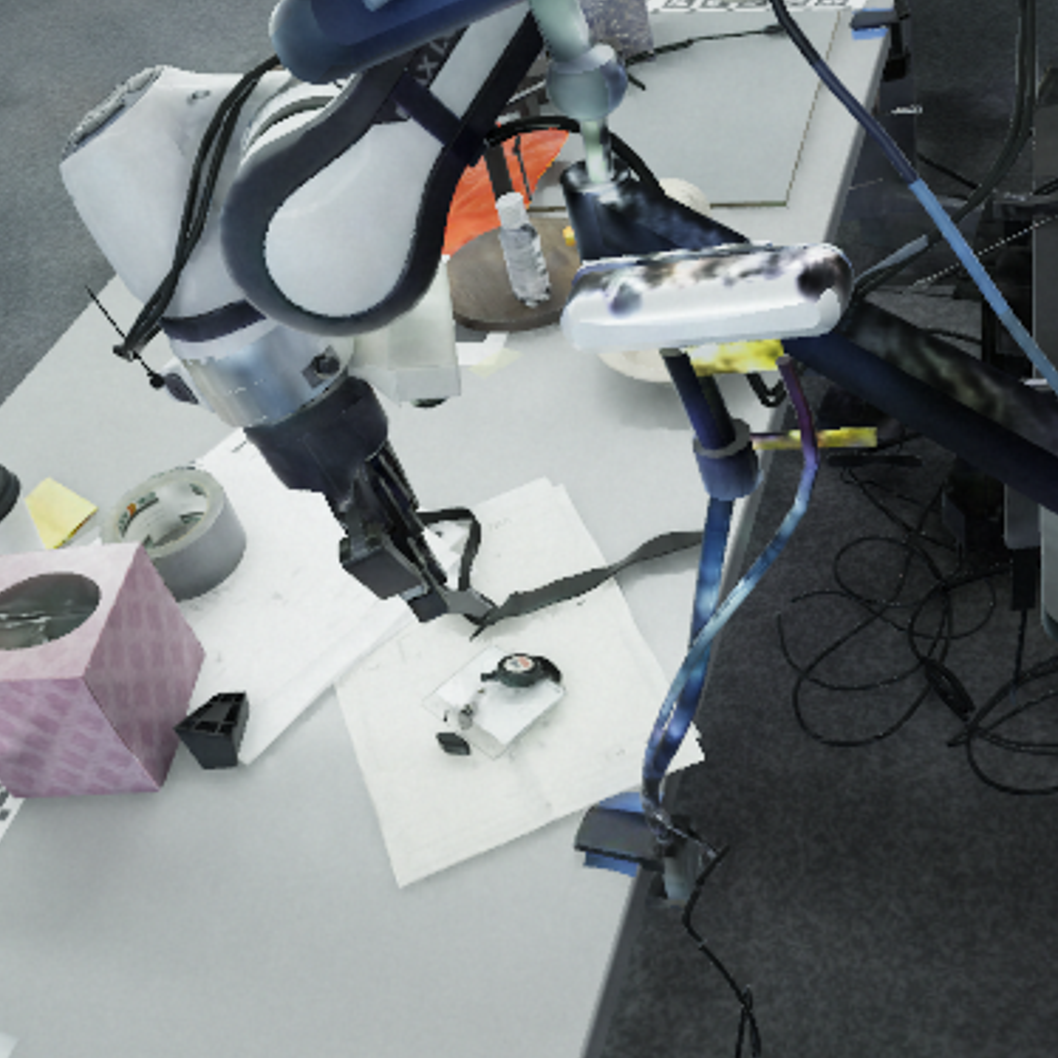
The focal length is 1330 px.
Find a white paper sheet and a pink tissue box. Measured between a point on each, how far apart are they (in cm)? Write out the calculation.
White paper sheet: at (544, 776), depth ~ 85.2 cm
Pink tissue box: at (63, 705), depth ~ 84.5 cm
Offset in the image plane ~ 30.8 cm
Depth offset = 85.2 - 84.5 = 0.7 cm
Straight-line distance = sqrt(offset in the image plane**2 + depth offset**2) = sqrt(30.8**2 + 0.7**2) = 30.8 cm
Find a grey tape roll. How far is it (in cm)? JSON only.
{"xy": [207, 567], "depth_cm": 102.6}
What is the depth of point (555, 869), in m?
0.805
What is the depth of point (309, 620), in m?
0.989
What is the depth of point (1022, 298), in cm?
115.5
